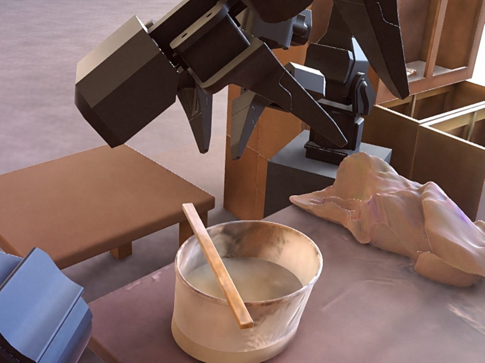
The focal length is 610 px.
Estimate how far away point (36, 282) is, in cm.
34.5
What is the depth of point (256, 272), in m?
0.569
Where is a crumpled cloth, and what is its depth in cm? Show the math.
Pixel: (402, 214)
Opposite edges: (381, 248), (416, 182)
Span in the image = √((416 − 381)² + (248 − 182)²) = 75 px
Actual span ≈ 8.3 cm
Depth = focal length × actual span ÷ span in the image = 610 × 8.3 ÷ 75 = 67.5 cm
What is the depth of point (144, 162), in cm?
114.0
